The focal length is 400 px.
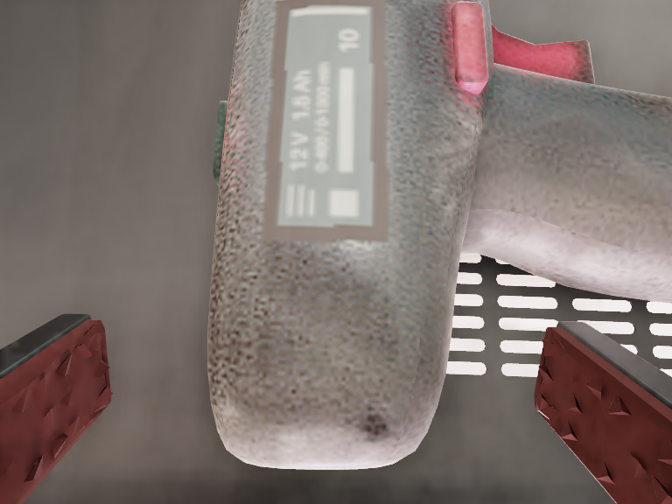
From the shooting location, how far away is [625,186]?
0.09 m

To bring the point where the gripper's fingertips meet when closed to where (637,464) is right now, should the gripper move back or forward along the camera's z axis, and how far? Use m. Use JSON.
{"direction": "back", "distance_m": 0.024}

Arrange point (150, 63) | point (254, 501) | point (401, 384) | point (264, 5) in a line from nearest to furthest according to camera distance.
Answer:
point (401, 384)
point (264, 5)
point (254, 501)
point (150, 63)

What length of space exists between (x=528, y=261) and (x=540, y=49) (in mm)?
58

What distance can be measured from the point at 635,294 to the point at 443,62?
0.07 metres

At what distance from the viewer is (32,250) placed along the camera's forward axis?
0.13 metres

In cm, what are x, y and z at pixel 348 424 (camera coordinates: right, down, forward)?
(0.2, 3.0, 6.9)

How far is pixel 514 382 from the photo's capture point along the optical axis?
0.402 feet

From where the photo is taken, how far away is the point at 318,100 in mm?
82

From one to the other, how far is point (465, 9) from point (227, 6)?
0.10 meters

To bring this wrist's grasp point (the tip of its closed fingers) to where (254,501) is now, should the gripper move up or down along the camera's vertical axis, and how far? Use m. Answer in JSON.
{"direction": "down", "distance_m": 0.050}

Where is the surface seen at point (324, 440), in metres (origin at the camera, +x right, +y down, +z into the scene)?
(-0.002, 0.033, 0.070)

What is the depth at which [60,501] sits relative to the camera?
0.11m

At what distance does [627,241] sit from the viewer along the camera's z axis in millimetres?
88

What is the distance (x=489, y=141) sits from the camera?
0.09m

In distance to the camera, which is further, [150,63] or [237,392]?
[150,63]

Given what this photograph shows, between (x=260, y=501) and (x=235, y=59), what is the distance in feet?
0.39

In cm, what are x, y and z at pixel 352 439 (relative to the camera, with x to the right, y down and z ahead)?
(0.3, 3.3, 7.0)

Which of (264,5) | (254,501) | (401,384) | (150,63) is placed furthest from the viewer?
(150,63)

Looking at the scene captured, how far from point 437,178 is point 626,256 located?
0.157 ft

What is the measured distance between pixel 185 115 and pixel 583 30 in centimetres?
15.1

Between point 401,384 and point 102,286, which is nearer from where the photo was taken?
point 401,384

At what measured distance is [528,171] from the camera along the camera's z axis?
89 mm

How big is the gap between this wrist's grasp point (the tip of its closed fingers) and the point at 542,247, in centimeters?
5.8

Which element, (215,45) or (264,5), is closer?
(264,5)

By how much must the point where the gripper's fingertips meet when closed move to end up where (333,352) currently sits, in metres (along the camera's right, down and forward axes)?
(0.001, -0.003, -0.004)

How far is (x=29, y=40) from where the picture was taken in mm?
145
